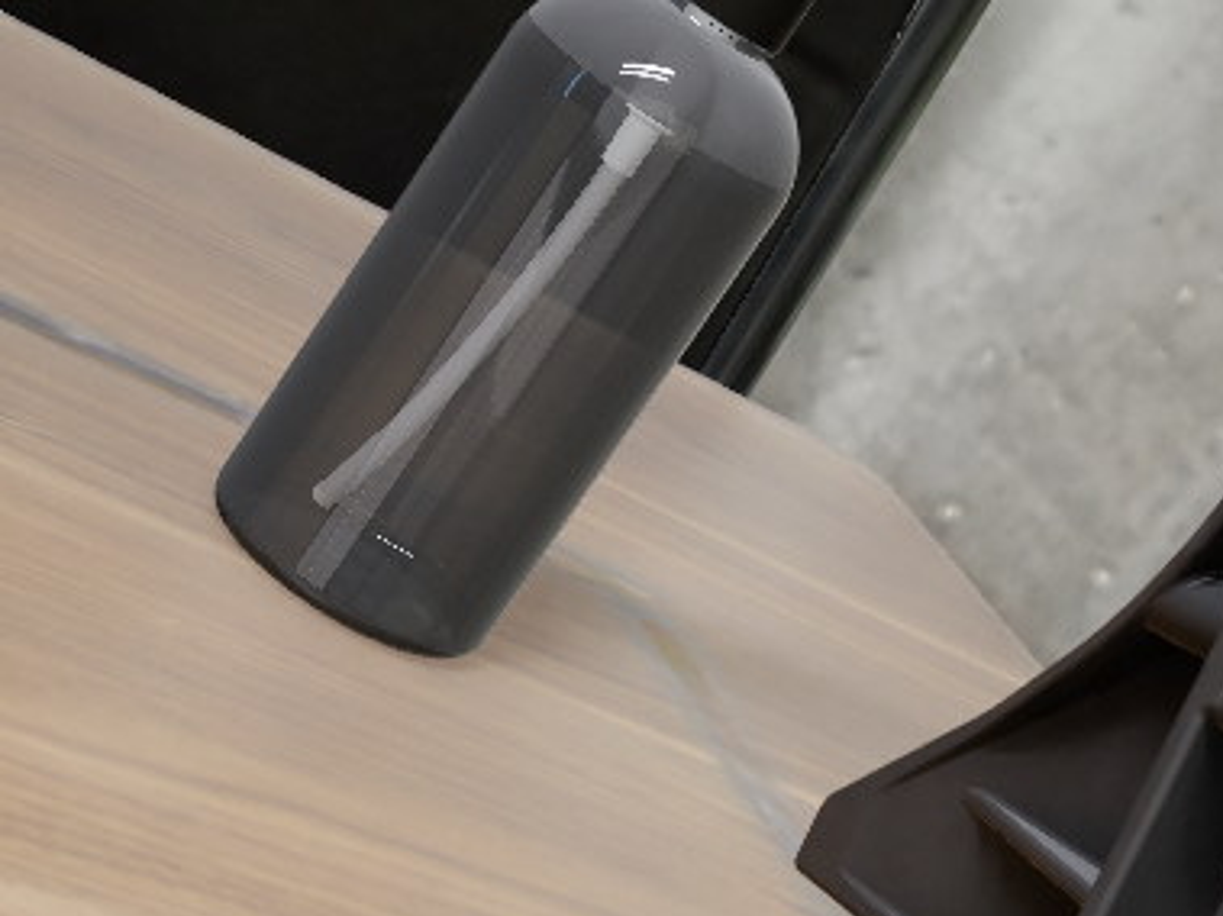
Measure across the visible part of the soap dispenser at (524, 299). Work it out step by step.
Physical size ~ 15.0 cm
Opposite edges: (319, 609), (712, 19)
Apparent size = sqrt((712 - 319)**2 + (609 - 19)**2) = 709 px
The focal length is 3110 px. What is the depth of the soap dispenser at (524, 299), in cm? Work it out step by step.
Distance from the camera = focal length * physical size / apparent size = 3110 * 15.0 / 709 = 65.8 cm
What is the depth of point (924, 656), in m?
0.96
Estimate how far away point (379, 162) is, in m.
1.05
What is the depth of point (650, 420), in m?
1.00
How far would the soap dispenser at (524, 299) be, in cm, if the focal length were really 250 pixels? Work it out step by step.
Distance from the camera = focal length * physical size / apparent size = 250 * 15.0 / 709 = 5.3 cm
